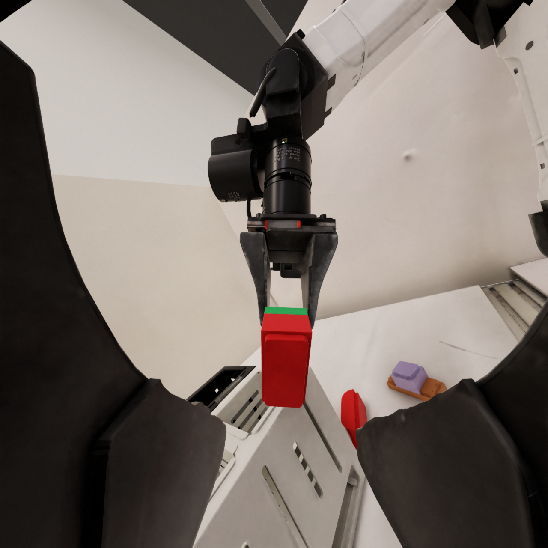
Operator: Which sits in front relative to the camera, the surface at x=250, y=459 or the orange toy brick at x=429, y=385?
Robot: surface at x=250, y=459
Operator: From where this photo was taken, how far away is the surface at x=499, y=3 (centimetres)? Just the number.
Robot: 17.6
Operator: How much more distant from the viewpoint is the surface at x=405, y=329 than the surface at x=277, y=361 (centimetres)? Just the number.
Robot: 28.4
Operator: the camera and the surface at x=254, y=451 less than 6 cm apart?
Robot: no
